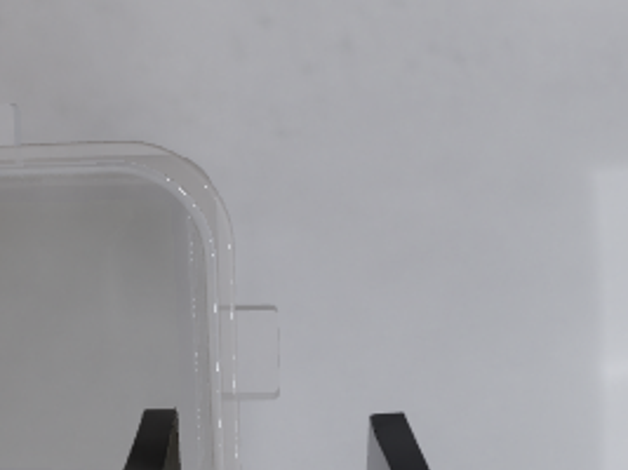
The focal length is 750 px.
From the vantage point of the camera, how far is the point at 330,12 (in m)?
0.205

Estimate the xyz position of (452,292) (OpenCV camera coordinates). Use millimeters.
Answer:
(42, 17, 221)

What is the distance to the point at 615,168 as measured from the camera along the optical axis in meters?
0.218

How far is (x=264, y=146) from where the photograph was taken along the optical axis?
21.0 cm

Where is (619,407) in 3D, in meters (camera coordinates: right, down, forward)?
(0.103, 0.057, 0.232)

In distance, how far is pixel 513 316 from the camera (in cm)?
22.4

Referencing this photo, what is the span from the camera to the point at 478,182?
0.216 meters

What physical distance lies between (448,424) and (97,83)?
14.8cm

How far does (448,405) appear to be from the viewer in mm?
227

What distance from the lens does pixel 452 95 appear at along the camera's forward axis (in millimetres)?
211

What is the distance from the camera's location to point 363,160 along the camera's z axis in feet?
0.697

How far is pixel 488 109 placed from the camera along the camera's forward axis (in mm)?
212

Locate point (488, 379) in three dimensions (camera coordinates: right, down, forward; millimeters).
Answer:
(55, 45, 227)
